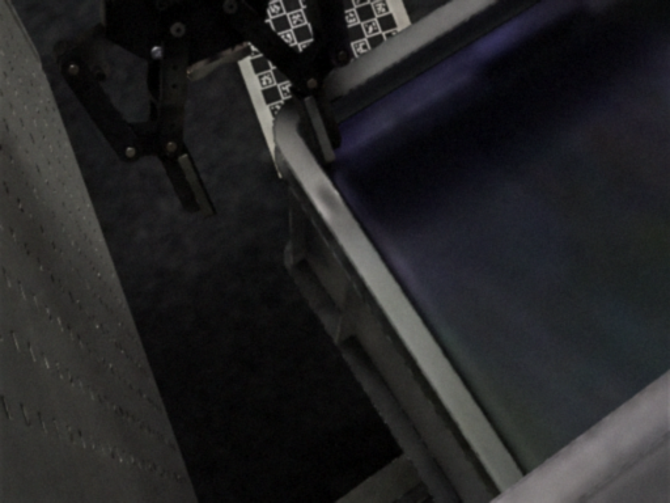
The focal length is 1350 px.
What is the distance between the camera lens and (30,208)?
0.852 m

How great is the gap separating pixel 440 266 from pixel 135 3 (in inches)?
7.78

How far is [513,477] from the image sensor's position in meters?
0.637

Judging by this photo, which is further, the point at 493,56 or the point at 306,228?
the point at 306,228

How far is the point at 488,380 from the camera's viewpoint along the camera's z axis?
0.659 metres

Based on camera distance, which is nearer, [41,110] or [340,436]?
[41,110]

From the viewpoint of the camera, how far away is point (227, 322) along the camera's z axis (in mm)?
1528

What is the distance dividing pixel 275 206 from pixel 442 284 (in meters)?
0.900

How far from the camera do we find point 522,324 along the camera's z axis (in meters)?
0.665

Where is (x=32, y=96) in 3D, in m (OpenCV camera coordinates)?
(-0.269, -0.138, 1.199)

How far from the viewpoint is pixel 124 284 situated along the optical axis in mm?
1533

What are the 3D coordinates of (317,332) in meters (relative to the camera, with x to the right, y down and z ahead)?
(-0.020, 0.091, 1.529)

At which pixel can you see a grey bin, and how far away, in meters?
[458, 455], 0.826 meters

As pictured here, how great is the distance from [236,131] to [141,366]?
350 mm

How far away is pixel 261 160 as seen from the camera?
1.567 metres

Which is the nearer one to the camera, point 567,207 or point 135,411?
point 567,207

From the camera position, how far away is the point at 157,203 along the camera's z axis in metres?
1.553

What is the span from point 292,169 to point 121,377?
44.7cm
